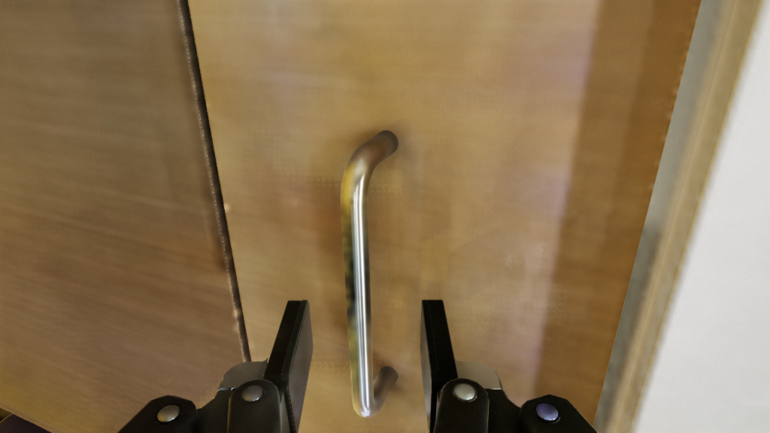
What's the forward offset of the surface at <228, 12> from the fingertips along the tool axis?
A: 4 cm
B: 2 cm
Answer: A
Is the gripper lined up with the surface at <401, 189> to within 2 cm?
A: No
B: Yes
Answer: A
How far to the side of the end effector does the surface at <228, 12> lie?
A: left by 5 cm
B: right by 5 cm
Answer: A
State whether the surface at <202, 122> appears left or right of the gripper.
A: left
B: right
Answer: A
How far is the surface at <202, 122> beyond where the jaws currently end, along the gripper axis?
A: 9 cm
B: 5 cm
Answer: B
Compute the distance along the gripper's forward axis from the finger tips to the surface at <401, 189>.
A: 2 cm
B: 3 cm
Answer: A
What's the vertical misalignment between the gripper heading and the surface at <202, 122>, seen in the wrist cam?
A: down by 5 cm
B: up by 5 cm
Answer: B
